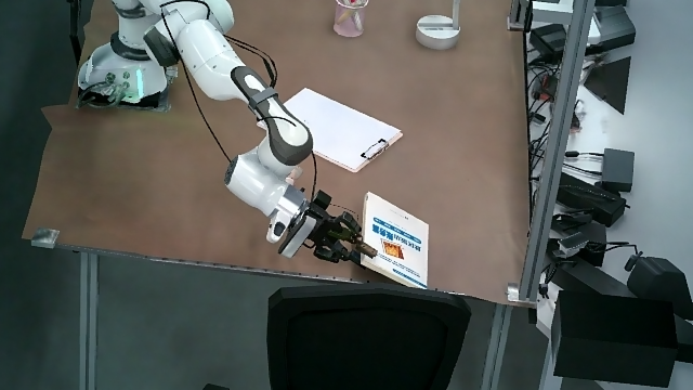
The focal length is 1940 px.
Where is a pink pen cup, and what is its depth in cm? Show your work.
Position in the image: (351, 27)
Endpoints: (335, 16), (363, 19)
Size in the image = sqrt((363 - 335)^2 + (19 - 16)^2) = 28 px
True size ≈ 7.5 cm
Depth = focal length * true size / size in the image = 1940 * 7.5 / 28 = 519.6 cm
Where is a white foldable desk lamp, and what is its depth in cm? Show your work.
Position in the image: (430, 26)
Endpoints: (417, 24), (458, 24)
Size in the image = 458 - 417 = 41 px
True size ≈ 11.1 cm
Depth = focal length * true size / size in the image = 1940 * 11.1 / 41 = 525.2 cm
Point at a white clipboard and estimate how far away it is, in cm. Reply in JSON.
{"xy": [345, 131], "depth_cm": 488.6}
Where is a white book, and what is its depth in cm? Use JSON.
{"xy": [381, 228], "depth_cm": 443.4}
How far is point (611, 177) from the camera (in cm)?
481.6
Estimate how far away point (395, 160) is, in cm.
481.5
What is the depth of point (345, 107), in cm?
497.0
